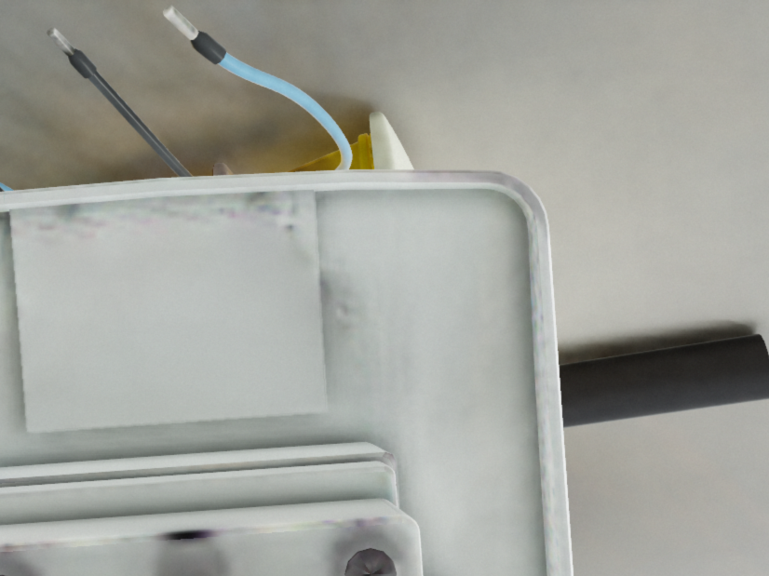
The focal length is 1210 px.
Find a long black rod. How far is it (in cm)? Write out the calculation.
Position in the image: (642, 396)
Endpoints: (660, 349), (669, 413)
Apparent size = sqrt((669 - 660)^2 + (413 - 349)^2) = 65 px
Real size: about 2.8 cm
Distance from the camera = focal length * real size / apparent size = 1210 * 2.8 / 65 = 52.1 cm
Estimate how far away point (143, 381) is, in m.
0.131
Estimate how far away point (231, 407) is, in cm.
13.1
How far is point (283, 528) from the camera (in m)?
0.103
